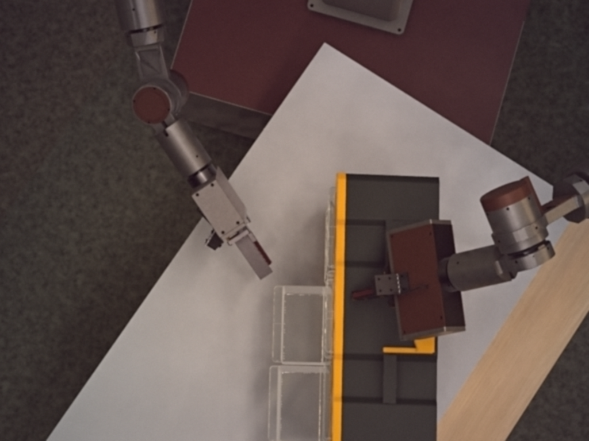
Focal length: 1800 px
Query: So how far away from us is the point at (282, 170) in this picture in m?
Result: 2.88 m
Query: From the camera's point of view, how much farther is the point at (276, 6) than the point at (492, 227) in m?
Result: 0.89 m
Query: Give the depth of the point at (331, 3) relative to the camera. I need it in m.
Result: 3.16 m
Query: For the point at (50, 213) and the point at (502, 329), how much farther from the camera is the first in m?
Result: 0.59 m
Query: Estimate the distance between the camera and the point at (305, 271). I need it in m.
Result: 2.85 m
